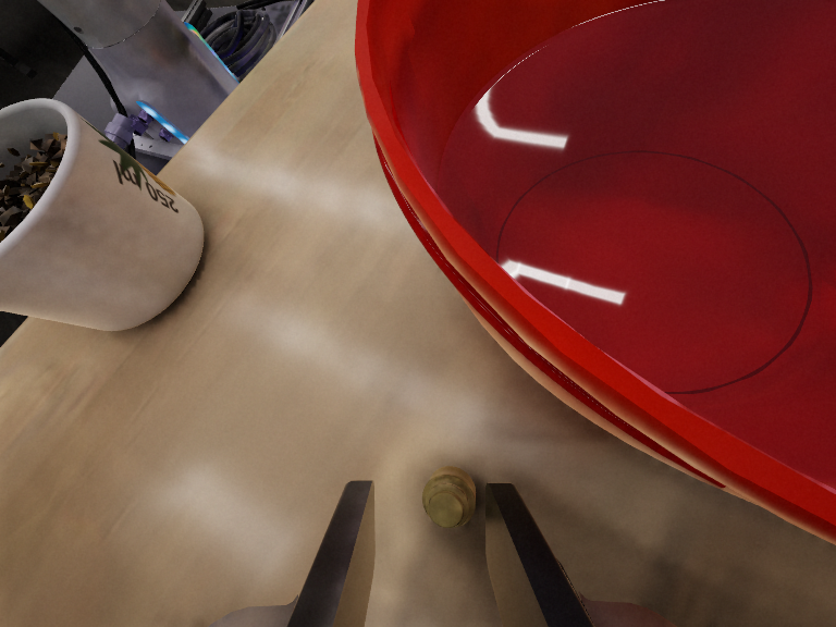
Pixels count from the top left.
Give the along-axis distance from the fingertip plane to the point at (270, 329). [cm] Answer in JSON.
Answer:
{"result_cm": 5.8}
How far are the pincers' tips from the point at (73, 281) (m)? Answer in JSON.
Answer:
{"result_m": 0.145}
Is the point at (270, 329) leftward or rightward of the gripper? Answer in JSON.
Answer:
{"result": "left"}
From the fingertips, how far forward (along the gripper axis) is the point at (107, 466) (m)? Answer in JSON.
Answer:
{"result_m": 0.053}
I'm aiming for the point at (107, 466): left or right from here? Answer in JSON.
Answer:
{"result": "left"}
